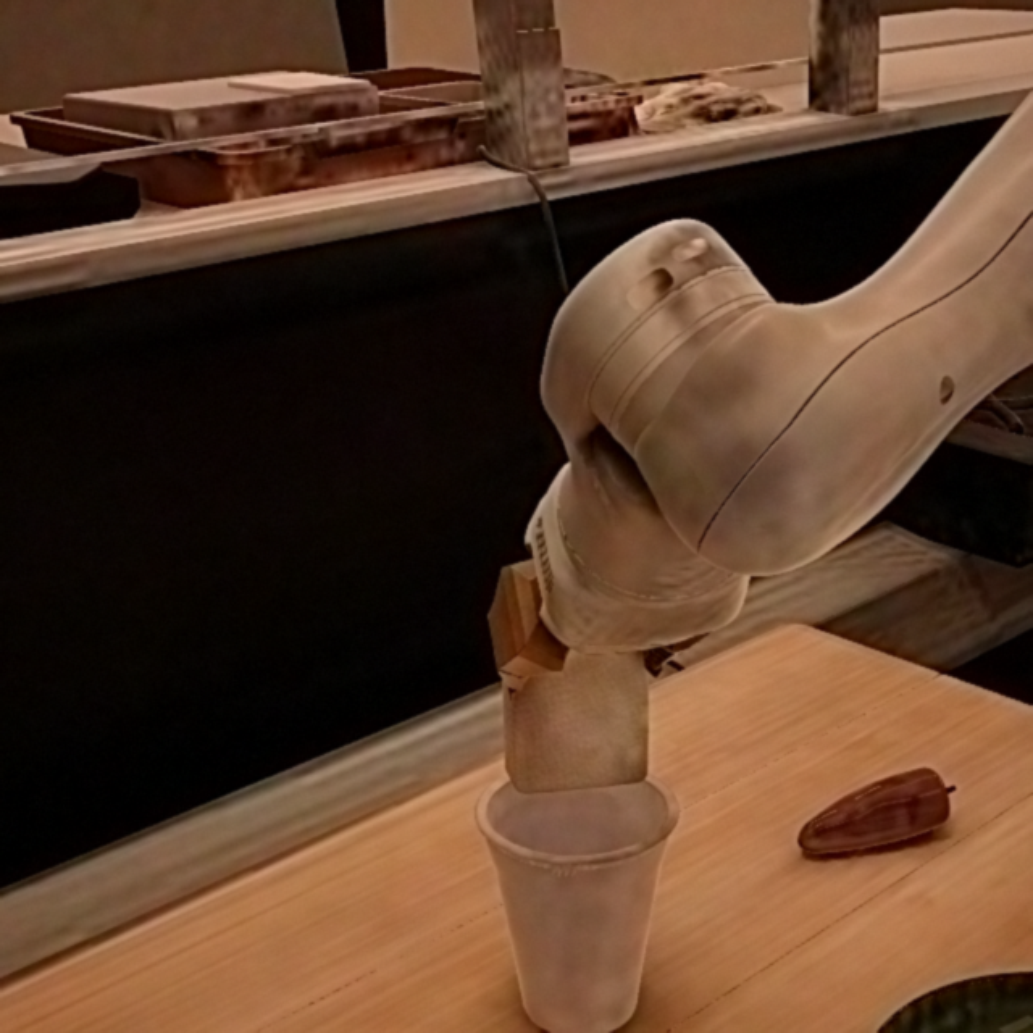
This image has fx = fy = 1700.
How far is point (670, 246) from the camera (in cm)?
58.4
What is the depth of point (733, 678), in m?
1.312
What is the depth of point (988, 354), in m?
0.583
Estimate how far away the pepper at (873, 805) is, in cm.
106.9
